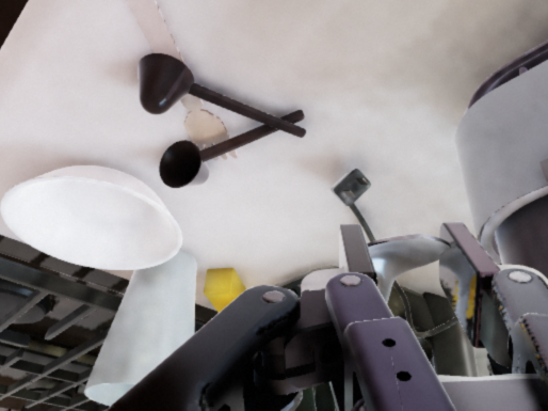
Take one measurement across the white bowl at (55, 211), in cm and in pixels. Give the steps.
Actual size ~ 13.1 cm
Edges: (1, 201), (181, 231)
Apparent size = sqrt((181 - 1)**2 + (231 - 201)**2) = 182 px
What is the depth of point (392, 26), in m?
0.285
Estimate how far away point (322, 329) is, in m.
0.110
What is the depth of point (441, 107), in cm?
33.3
